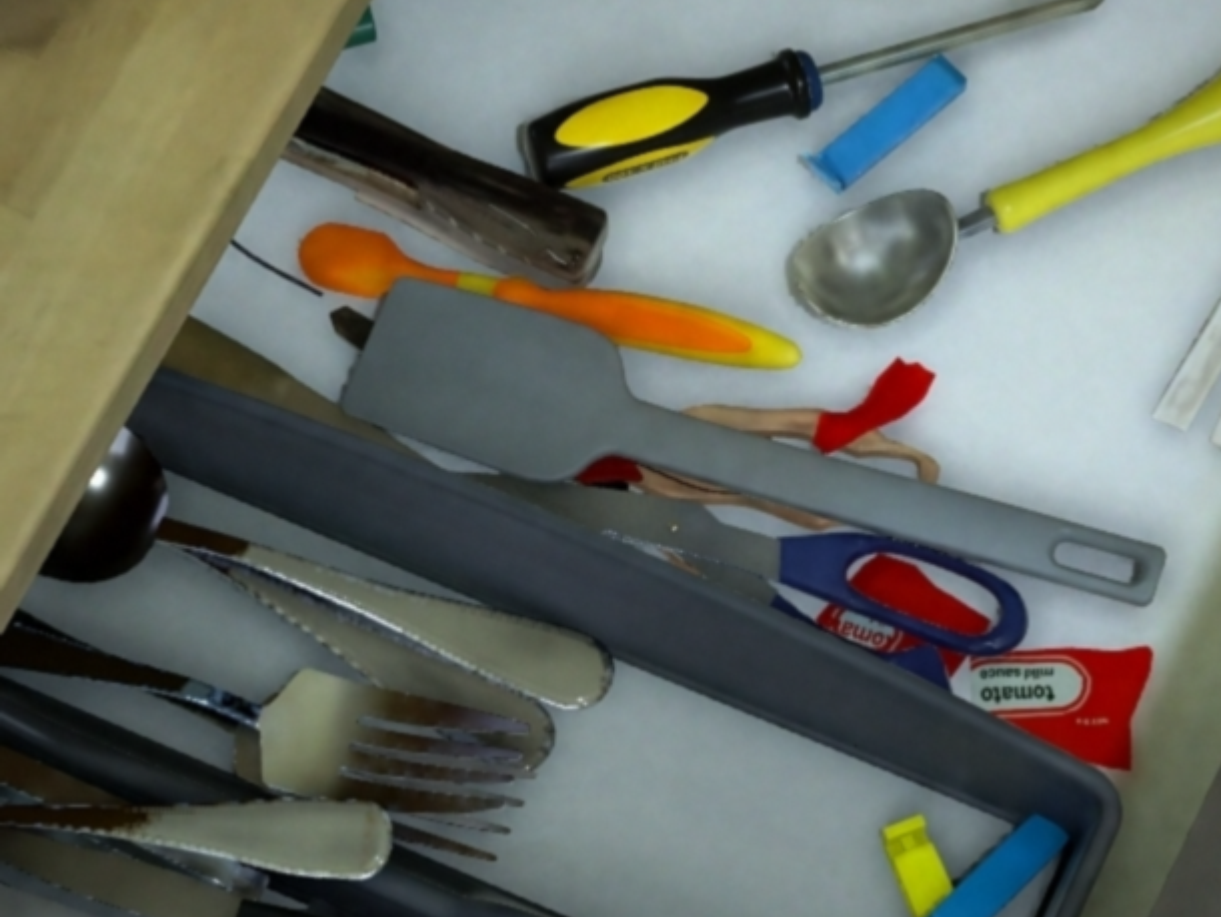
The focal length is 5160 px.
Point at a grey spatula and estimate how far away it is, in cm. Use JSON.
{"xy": [455, 401], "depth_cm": 160.8}
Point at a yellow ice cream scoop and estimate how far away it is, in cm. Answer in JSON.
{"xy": [903, 261], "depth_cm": 163.9}
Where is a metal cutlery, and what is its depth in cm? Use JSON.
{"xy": [271, 839], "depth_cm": 153.9}
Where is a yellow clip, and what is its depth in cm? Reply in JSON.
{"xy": [909, 839], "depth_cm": 155.6}
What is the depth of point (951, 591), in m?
1.60
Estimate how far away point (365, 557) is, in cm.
159.5
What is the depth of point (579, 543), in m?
1.55
